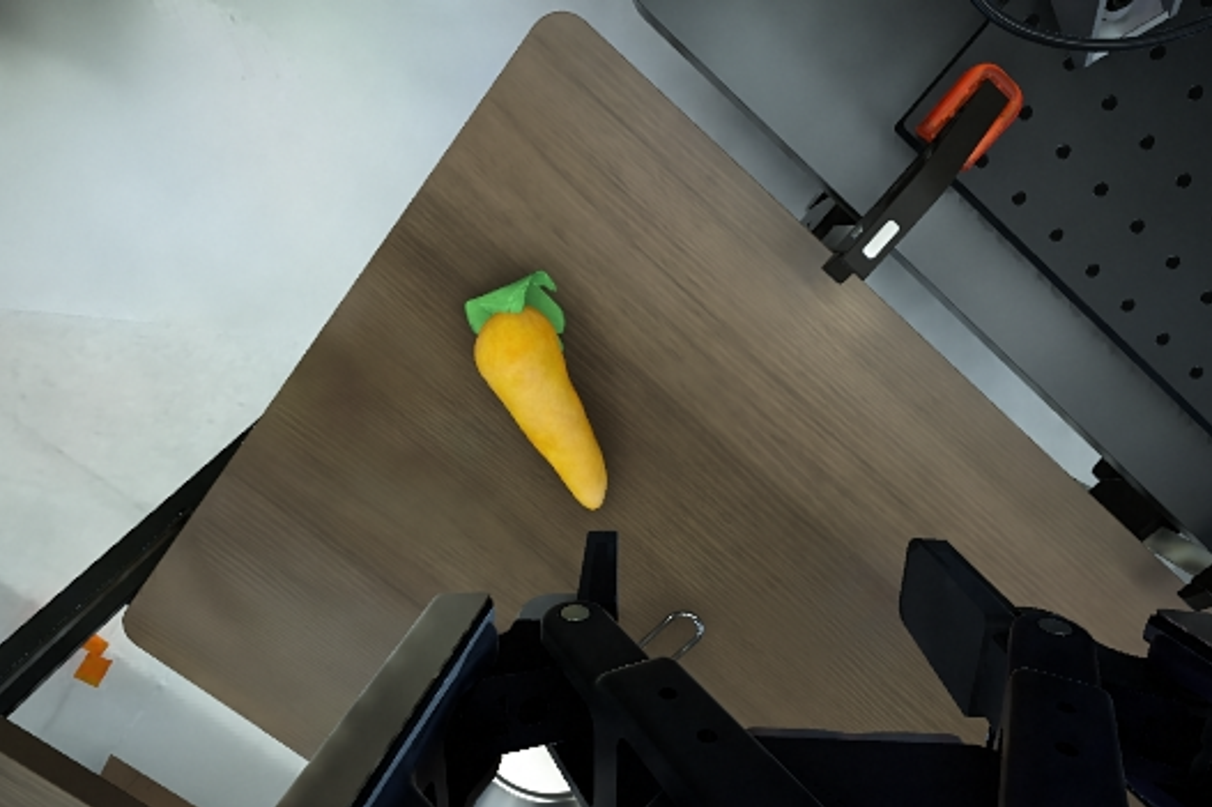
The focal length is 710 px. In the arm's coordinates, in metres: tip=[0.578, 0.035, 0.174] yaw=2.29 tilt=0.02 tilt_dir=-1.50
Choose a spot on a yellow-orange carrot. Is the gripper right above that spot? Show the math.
Yellow-orange carrot: at (518, 375)
Going straight down, the gripper lands at: (692, 381)
Offset right in the picture ≈ -0.086 m
Offset up in the picture ≈ 0.008 m
Picture right, in the arm's axes = (cos(yaw), sin(yaw)) = (cos(2.29), sin(2.29)) = (-0.659, 0.752)
Picture up, in the arm's axes = (-sin(yaw), cos(yaw)) = (-0.752, -0.659)
Move = offset right × picture right + offset up × picture up = -0.086 × (-0.659, 0.752) + 0.008 × (-0.752, -0.659) = (0.051, -0.070) m
New position = tip + move = (0.578, 0.035) + (0.051, -0.070) = (0.629, -0.035) m
Distance to move = √(0.051² + (-0.070)²) = 0.087 m
Lined up (within 0.02 m)? 0.087 ≥ 0.02, so no
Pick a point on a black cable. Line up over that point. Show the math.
Black cable: at (1047, 37)
Going straight down, the gripper lands at: (692, 381)
Offset right in the picture ≈ 0.104 m
Offset up in the picture ≈ 0.137 m
Picture right, in the arm's axes = (cos(yaw), sin(yaw)) = (cos(2.29), sin(2.29)) = (-0.659, 0.752)
Picture up, in the arm's axes = (-sin(yaw), cos(yaw)) = (-0.752, -0.659)
Move = offset right × picture right + offset up × picture up = 0.104 × (-0.659, 0.752) + 0.137 × (-0.752, -0.659) = (-0.172, -0.012) m
New position = tip + move = (0.578, 0.035) + (-0.172, -0.012) = (0.406, 0.023) m
Distance to move = √((-0.172)² + (-0.012)²) = 0.172 m
Lined up already (within 0.02 m)? 0.172 ≥ 0.02, so no
